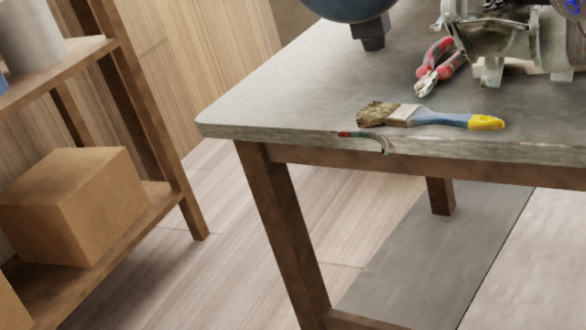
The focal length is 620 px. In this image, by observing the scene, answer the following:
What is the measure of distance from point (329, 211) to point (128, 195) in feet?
2.01

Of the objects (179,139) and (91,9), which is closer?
(91,9)

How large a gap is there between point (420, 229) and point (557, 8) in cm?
130.8

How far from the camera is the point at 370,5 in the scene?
0.96 metres

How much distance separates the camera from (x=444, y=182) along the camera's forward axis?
1715 millimetres

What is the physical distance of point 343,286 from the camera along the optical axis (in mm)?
1640

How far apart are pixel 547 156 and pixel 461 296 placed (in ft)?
2.85

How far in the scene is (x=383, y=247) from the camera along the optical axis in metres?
1.72

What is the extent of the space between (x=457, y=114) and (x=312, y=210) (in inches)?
47.31

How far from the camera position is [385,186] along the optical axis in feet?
6.56

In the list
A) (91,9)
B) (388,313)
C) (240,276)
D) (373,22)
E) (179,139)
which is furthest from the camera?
(179,139)

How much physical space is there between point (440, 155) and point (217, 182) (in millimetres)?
1602

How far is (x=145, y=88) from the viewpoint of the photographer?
1.75m

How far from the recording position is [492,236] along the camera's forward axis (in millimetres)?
1662

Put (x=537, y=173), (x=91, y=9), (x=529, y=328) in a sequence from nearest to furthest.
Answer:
(x=537, y=173), (x=529, y=328), (x=91, y=9)

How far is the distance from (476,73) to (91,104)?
1.60 metres

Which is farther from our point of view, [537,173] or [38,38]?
[38,38]

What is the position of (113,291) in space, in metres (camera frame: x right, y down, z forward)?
(-0.545, 0.386, 1.892)

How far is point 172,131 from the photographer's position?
2515 mm

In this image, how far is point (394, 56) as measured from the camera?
1036 mm

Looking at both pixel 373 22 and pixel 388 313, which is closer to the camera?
pixel 373 22

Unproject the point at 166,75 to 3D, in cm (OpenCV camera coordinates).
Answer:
(-50.5, -35.6, 247.4)

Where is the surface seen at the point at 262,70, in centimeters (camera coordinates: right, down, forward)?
(-5.7, -17.5, 114.9)
